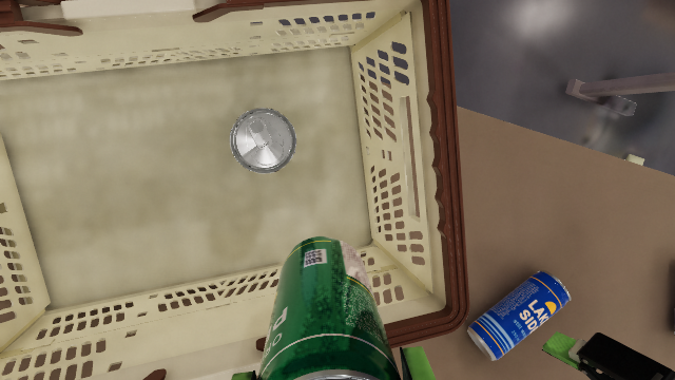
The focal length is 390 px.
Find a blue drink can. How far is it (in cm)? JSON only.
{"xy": [489, 330], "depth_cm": 50.4}
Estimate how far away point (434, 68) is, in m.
0.26
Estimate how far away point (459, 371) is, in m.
0.56
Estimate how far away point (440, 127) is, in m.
0.26
